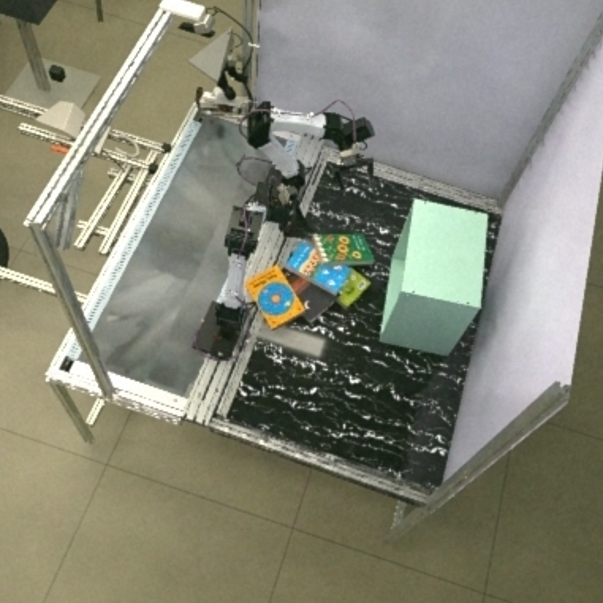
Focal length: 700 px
Let me check the distance from the dark book near 304,288 to the mint green shelf near 428,310. (in m)
0.47 metres
Tell which is farther away: the yellow green book near 360,285 or point 27,453.
point 27,453
the mint green shelf near 428,310 further than 3 metres from cam
Yes or no?
no
Tell me how far it is between the yellow green book near 360,285 and point 182,589. (in m)
1.34 metres
Point 182,589 is how far from the camera in m?
2.64 metres
Verify: point 117,456 has smaller depth from the camera than the dark book near 304,288. Yes or no?
no
